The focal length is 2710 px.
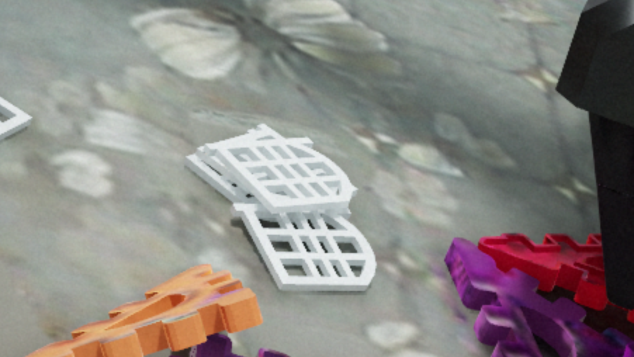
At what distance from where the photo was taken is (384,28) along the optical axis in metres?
0.765

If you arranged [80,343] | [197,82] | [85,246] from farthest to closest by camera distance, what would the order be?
[197,82] > [85,246] > [80,343]

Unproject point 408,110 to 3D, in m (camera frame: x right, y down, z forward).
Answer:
(0.025, -0.018, 0.730)

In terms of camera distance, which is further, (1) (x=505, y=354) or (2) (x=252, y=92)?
(2) (x=252, y=92)

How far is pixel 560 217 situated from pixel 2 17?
0.505ft

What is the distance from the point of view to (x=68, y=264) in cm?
61.5

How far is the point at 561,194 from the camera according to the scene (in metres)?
0.720

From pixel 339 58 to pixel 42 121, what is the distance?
10.9 centimetres

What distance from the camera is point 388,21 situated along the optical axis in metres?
0.769

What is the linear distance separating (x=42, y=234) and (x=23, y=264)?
15mm

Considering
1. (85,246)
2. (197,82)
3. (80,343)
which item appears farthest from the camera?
(197,82)

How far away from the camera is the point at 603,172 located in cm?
64.0

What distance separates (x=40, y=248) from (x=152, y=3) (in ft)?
0.431

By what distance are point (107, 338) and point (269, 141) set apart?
11.8cm

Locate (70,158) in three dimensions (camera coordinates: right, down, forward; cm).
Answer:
(-5.9, -0.5, 65.3)

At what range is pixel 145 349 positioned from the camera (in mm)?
574

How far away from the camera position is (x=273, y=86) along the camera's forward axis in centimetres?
71.6

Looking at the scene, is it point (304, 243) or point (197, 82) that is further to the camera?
point (197, 82)

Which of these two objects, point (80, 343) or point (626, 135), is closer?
point (80, 343)

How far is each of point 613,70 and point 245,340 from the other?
0.358 ft

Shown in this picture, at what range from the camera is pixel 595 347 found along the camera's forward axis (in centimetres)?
65.0

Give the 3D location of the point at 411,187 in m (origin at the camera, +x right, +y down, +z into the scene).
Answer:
(0.024, 0.002, 0.696)

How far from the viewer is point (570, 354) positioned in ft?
2.129
